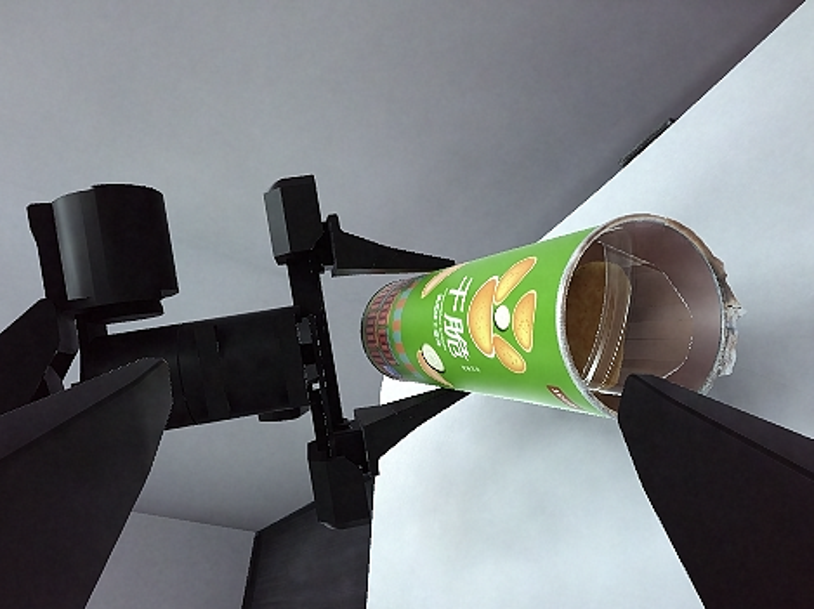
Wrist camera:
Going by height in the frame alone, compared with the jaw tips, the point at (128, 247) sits higher.
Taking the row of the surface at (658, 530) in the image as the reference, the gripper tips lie above it.
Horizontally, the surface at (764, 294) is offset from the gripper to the right.
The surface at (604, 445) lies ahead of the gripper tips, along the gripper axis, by 17.4 cm.
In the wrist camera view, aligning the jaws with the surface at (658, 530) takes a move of 13.6 cm to the right and 14.6 cm down.
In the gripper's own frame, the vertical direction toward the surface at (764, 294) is down.
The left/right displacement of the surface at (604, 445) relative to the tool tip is 12.9 cm to the right.
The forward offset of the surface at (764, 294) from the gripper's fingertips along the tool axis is 15.0 cm.
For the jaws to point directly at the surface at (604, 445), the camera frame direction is down.
